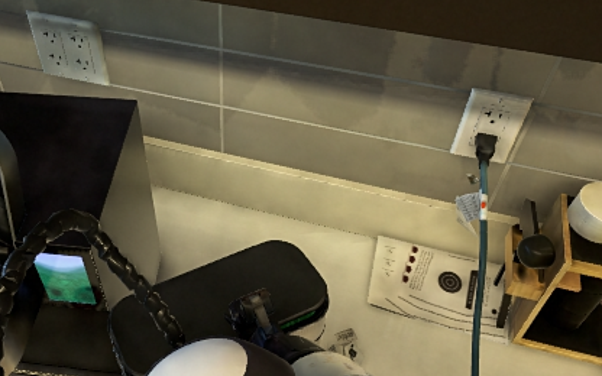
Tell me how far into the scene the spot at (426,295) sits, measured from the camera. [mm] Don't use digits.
nine hundred eighty millimetres
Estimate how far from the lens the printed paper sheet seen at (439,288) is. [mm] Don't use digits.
nine hundred ninety millimetres
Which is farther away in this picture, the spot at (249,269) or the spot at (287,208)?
the spot at (287,208)
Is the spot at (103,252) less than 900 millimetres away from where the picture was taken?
yes
